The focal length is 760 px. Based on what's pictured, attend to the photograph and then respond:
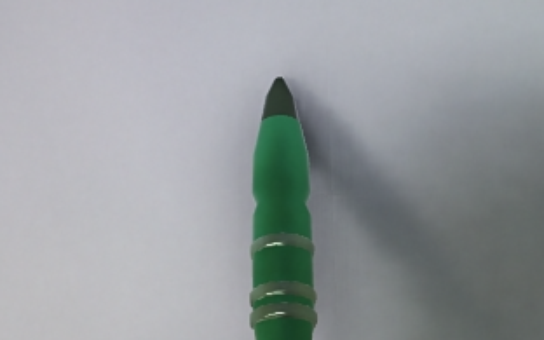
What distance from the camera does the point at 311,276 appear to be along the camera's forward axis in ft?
0.34

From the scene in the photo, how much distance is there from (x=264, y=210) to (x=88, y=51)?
0.160ft

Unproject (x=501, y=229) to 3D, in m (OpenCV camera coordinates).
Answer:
(0.037, 0.010, 0.121)

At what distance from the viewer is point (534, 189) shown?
0.12 meters

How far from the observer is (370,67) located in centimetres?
11.9

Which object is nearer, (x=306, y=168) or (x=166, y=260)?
(x=306, y=168)

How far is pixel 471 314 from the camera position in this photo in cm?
12.7

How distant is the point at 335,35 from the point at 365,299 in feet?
0.15

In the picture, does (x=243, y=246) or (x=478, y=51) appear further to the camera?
(x=243, y=246)

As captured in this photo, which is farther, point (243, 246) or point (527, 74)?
point (243, 246)

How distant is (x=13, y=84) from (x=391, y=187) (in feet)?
0.24

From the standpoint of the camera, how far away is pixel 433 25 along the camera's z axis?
11.4 cm

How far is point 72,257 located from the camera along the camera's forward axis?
150 mm

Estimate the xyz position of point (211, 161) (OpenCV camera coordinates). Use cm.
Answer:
(-1.1, -0.2, 13.3)

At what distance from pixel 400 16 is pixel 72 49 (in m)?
0.06

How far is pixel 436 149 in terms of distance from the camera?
0.393 ft

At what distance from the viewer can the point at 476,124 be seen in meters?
0.12
